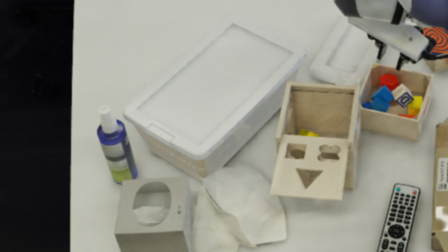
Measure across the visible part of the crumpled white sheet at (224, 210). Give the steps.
True size ≈ 13.6 cm
Edge pixels: (210, 174), (238, 245)
Size in pixels = sqrt((238 - 210)^2 + (245 - 174)^2) = 76 px
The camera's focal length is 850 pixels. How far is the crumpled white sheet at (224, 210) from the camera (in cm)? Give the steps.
Distance from the camera = focal length * true size / size in pixels = 850 * 13.6 / 76 = 152.1 cm
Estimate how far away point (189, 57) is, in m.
1.696
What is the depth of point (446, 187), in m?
1.544
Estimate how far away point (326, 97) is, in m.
1.624
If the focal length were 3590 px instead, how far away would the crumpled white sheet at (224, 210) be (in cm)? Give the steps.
Distance from the camera = focal length * true size / size in pixels = 3590 * 13.6 / 76 = 642.4 cm
